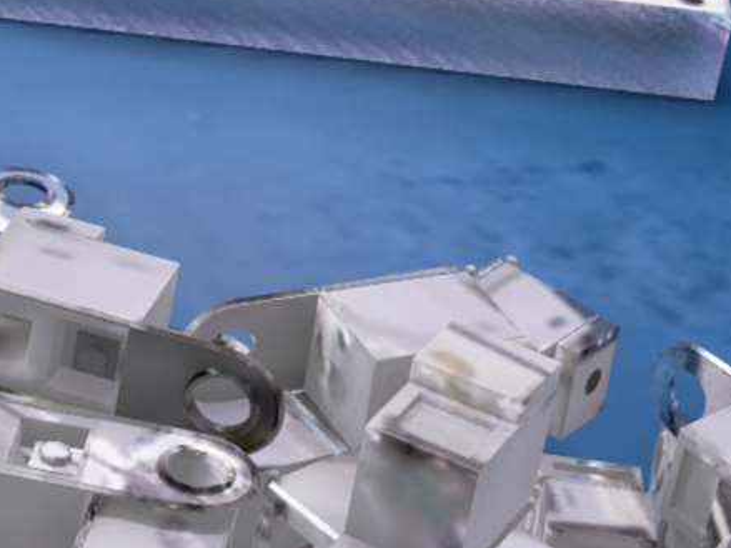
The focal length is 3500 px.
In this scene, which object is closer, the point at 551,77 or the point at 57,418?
the point at 57,418

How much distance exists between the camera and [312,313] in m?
0.493

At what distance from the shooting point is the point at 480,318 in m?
0.493

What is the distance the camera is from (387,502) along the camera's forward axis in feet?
1.437

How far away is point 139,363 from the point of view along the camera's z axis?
1.497 ft

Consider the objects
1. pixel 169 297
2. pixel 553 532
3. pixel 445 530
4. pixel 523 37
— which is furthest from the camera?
pixel 523 37

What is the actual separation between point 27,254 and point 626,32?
0.830 ft

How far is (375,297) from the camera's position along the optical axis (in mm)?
493

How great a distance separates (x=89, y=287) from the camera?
46.0cm

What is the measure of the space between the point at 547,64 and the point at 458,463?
0.275 metres

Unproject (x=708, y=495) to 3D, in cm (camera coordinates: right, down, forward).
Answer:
(5.0, 3.2, 51.4)

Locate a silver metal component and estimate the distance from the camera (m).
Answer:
(327,427), 0.494 m

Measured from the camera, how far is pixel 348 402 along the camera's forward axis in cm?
48.9

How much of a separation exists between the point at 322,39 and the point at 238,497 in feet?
0.836

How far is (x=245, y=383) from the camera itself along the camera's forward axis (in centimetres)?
45.3

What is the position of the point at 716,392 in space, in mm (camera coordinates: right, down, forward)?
(53, 18, 530)

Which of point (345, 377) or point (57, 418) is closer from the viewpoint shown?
point (57, 418)

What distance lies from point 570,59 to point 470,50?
0.020 meters
